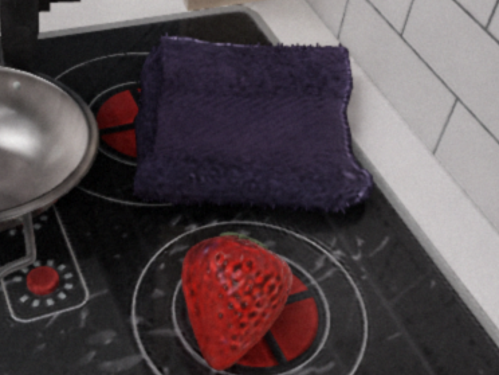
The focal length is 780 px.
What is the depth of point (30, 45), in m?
0.338
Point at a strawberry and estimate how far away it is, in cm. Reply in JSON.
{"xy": [228, 304], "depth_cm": 26.7}
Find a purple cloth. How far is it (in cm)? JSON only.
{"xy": [303, 161], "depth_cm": 34.3}
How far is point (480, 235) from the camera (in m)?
0.353
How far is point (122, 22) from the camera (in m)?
0.419
